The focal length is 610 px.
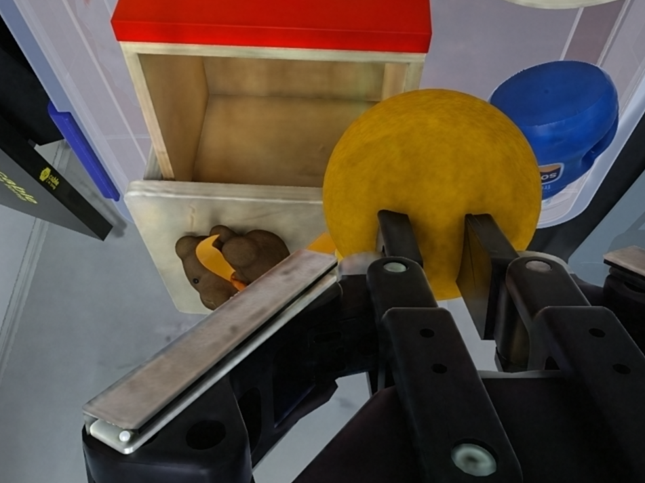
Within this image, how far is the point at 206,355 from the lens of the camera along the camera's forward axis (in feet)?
0.31

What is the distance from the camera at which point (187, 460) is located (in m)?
0.08

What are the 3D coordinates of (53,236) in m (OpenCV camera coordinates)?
(-0.623, -0.013, 1.391)

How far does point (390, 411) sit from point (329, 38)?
15.6cm

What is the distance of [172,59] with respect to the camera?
0.27 m

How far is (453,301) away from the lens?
126.1cm

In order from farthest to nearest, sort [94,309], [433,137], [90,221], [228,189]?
[94,309], [90,221], [228,189], [433,137]

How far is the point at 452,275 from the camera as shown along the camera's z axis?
0.17m

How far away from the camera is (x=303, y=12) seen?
0.709ft

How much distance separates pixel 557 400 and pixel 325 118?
0.27 metres

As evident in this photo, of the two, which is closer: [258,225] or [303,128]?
[258,225]

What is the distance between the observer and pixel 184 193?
0.922ft

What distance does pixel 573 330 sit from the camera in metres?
0.10

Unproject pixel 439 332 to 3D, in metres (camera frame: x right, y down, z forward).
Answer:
(0.019, 0.015, 0.100)

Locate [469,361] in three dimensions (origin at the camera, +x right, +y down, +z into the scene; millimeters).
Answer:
(22, 18, 94)

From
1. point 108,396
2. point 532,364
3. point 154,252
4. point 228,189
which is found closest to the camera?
point 108,396

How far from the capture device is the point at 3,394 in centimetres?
120.9

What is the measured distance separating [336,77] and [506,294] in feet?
0.78

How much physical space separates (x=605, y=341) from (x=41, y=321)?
135.8 centimetres

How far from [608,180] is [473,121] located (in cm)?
43.0

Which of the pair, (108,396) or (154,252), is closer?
(108,396)

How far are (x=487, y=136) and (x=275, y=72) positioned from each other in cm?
20.5

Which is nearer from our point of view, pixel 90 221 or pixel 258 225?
pixel 258 225
